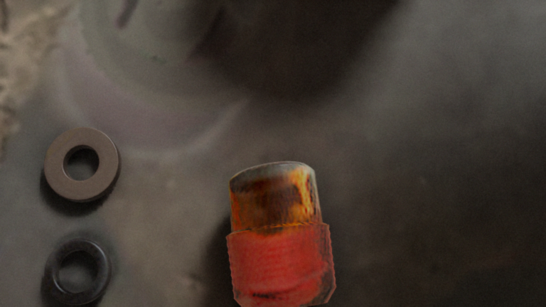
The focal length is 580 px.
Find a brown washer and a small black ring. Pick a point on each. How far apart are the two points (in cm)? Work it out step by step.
Brown washer: pixel (68, 143), depth ≈ 19.0 cm
Small black ring: pixel (101, 253), depth ≈ 18.1 cm
Gap across the image ≈ 3.7 cm
Depth gap = 19.0 − 18.1 = 0.9 cm
Straight-line distance = √(gap across the image² + depth gap²) = √(3.7² + 0.9²) = 3.8 cm
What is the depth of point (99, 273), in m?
0.18
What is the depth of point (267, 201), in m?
0.16
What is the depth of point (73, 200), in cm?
18.6
